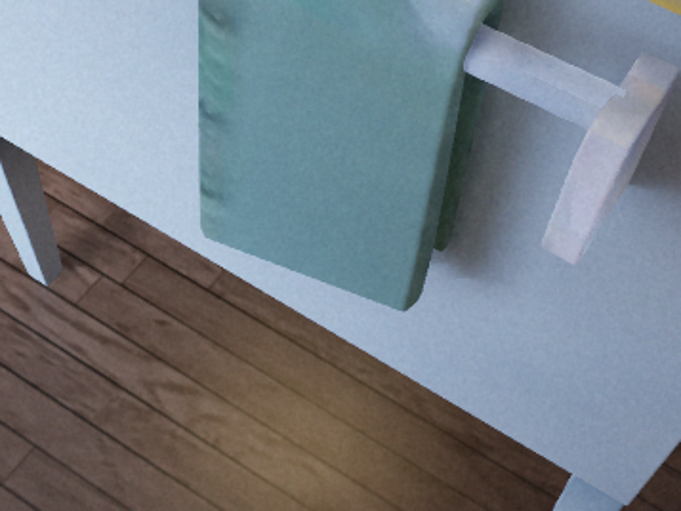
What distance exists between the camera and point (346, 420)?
1.241 m

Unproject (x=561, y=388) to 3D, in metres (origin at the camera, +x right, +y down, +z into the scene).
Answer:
(0.165, 0.099, 0.763)

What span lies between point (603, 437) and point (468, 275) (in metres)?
0.176

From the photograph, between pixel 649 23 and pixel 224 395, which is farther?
pixel 224 395

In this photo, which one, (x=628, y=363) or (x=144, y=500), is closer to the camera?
(x=628, y=363)

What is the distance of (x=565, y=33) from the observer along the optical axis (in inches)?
20.22

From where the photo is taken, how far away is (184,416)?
1.235 metres

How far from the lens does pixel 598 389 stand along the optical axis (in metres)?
0.737

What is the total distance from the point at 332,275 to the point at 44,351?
0.694 m

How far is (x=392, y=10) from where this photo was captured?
49.0 centimetres

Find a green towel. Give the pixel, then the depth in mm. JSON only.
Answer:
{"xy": [317, 119], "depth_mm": 574}

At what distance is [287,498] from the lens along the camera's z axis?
3.891ft

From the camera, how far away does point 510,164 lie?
612 millimetres

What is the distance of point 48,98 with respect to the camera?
896 millimetres

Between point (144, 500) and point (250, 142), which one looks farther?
point (144, 500)

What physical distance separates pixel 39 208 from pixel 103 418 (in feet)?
0.848

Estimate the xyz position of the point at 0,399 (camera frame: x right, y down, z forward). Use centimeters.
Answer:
(-40.3, 17.1, 123.6)

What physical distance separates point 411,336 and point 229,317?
0.512 meters
